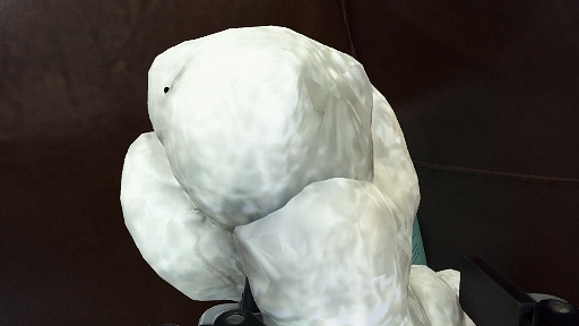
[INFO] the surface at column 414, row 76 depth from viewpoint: 32 cm.
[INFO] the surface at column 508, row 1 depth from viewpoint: 25 cm.
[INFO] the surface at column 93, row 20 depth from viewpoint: 22 cm.
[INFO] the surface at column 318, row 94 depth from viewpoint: 11 cm.
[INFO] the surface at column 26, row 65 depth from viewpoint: 20 cm.
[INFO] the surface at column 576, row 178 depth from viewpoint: 27 cm.
